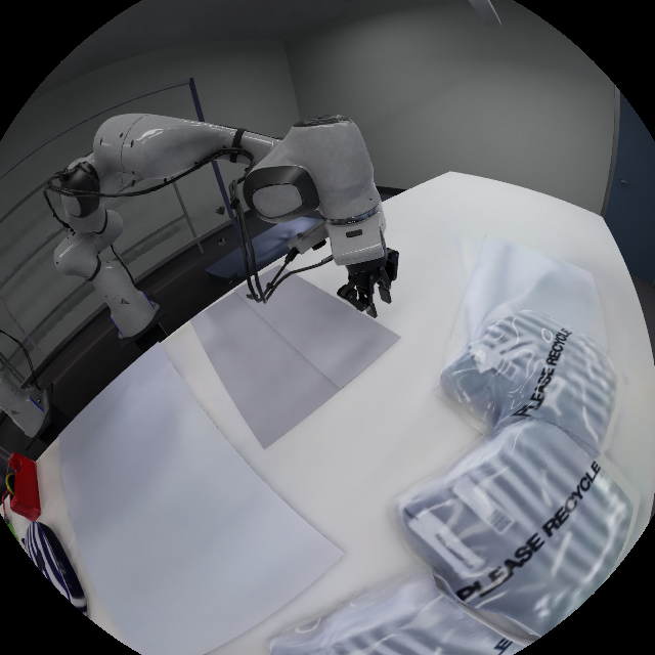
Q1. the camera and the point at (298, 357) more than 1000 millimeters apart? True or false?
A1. false

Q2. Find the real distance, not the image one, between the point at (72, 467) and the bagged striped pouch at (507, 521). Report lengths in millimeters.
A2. Estimated: 873 millimeters.

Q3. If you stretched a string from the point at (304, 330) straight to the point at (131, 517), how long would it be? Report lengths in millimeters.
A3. It comes to 543 millimeters.

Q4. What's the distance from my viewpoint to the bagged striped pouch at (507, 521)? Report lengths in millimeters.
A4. It's about 186 millimeters away.

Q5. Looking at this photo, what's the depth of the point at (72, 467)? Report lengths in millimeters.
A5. Roughly 353 millimeters.

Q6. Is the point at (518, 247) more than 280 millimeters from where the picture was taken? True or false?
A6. true

